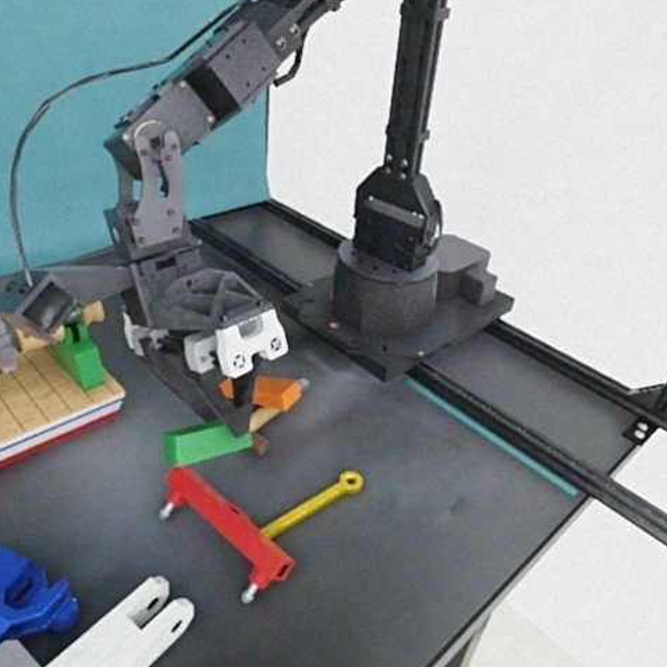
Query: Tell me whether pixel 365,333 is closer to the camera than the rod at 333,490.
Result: Nope
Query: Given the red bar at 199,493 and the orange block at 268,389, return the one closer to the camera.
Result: The red bar is nearer.
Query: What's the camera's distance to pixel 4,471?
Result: Depth: 53.1 centimetres.
